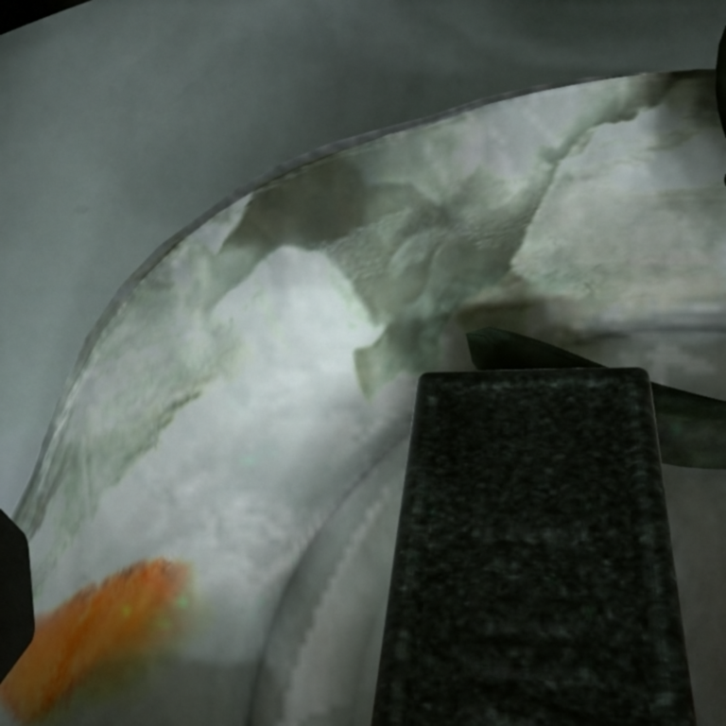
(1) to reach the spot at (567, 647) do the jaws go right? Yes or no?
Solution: yes
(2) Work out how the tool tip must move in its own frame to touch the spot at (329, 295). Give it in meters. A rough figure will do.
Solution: left 0.01 m, up 0.02 m, forward 0.12 m
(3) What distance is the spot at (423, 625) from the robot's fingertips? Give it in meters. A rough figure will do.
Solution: 0.05 m
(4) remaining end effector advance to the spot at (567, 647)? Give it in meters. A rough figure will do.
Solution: 0.04 m
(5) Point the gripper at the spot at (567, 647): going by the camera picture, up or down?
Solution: down
